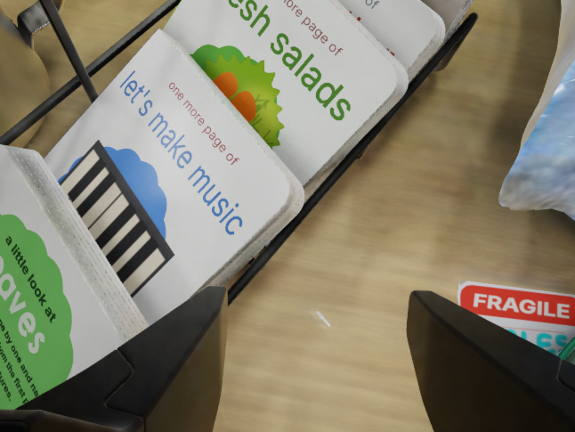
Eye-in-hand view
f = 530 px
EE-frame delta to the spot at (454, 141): Right by 7.7 cm / up by 0.6 cm / forward by 15.1 cm
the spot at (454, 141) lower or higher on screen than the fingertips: Higher
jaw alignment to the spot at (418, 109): Right by 6.2 cm / up by 2.0 cm
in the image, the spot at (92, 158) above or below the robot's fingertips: Above
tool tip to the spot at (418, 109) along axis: 16.0 cm
